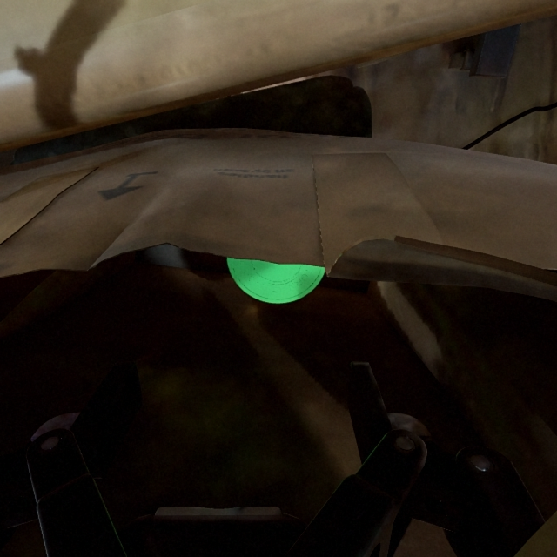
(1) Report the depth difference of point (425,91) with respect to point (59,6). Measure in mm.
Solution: 677 millimeters.
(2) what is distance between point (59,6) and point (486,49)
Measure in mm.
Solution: 802 millimeters.
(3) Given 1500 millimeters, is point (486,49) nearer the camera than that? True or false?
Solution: True.
